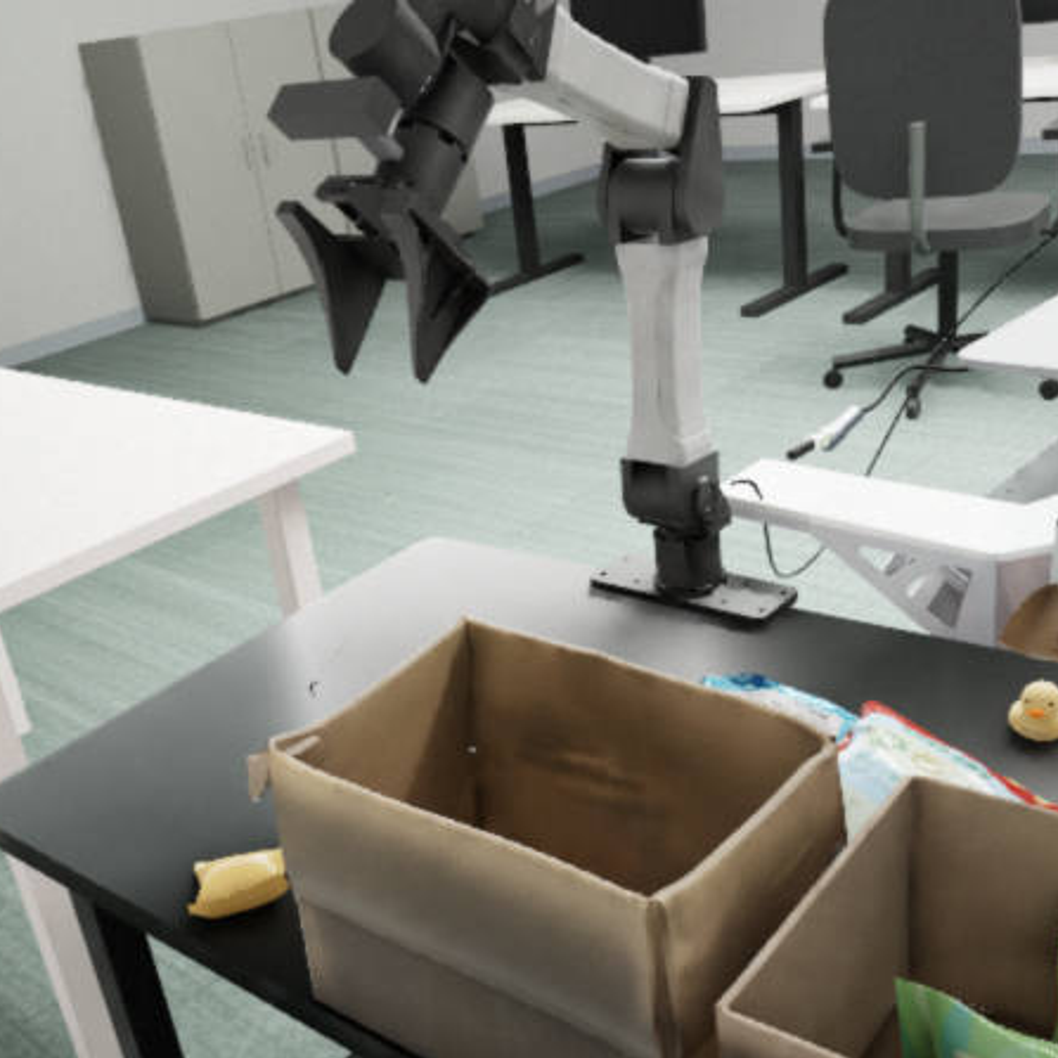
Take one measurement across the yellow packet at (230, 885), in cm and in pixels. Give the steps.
Actual span ≈ 6.1 cm
Edges: (198, 892), (283, 875)
Span in pixels = √((283 − 198)² + (892 − 875)²) = 87 px
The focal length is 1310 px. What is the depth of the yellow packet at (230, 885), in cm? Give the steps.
Distance = focal length × actual span ÷ span in pixels = 1310 × 6.1 ÷ 87 = 91.9 cm
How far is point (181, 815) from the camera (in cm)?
104.2
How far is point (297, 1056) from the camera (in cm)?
168.0
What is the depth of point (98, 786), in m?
1.10
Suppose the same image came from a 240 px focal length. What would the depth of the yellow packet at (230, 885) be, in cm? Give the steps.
Distance = focal length × actual span ÷ span in pixels = 240 × 6.1 ÷ 87 = 16.8 cm
